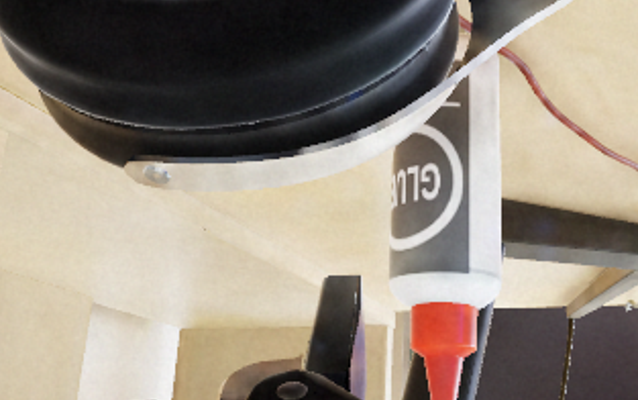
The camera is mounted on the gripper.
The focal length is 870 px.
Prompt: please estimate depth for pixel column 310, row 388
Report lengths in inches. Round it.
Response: Somewhere near 4 in.

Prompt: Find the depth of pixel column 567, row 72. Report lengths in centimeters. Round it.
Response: About 36 cm.

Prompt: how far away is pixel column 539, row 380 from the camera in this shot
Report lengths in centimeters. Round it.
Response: Around 183 cm.

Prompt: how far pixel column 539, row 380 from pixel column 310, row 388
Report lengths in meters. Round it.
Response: Approximately 1.82 m.

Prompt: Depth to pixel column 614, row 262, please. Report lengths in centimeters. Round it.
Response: Estimated at 59 cm.

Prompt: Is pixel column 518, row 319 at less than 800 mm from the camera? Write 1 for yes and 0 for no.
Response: 0

